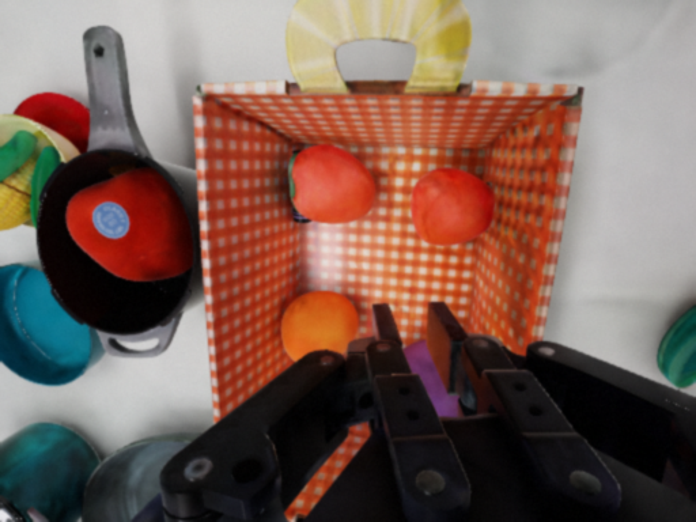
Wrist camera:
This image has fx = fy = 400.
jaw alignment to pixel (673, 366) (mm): right 192 and down 66
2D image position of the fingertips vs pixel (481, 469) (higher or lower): higher
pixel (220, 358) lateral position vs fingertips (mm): left 100
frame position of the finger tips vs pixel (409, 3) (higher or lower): lower
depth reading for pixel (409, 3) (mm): 156
